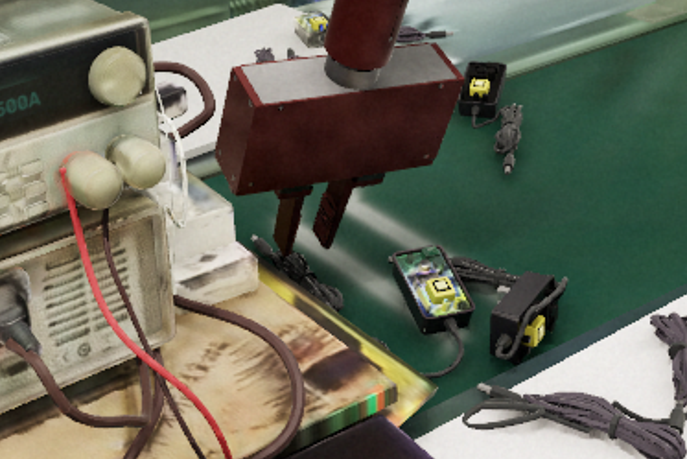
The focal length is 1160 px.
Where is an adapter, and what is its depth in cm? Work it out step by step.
Location: (431, 295)
Edges: (407, 302), (458, 276)
Size in the image = √((458 − 407)² + (302 − 276)²) = 57 px
Actual size ≈ 4.4 cm
Depth = focal length × actual size ÷ size in the image = 1160 × 4.4 ÷ 57 = 89.5 cm
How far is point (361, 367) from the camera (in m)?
0.693
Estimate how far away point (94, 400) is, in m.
0.683
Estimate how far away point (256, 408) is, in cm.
66.5
